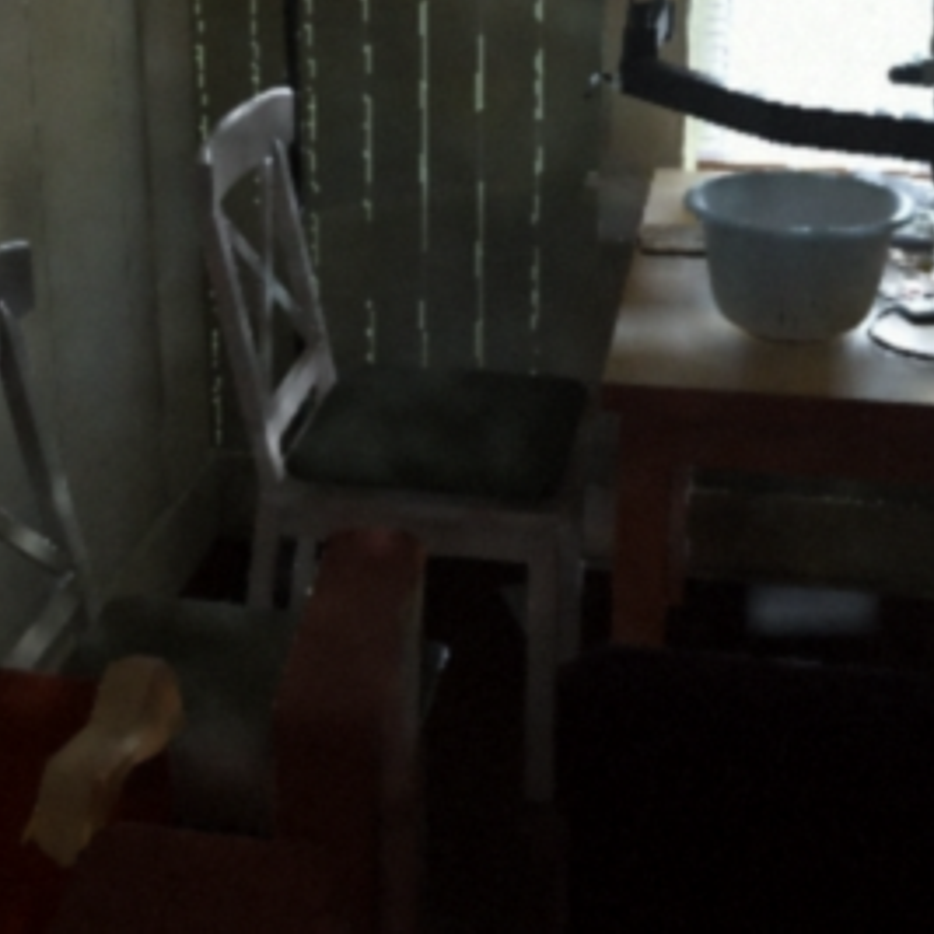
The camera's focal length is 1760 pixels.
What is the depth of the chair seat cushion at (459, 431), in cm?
247.5
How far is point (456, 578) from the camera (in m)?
3.057
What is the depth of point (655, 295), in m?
2.232
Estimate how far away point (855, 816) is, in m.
1.033
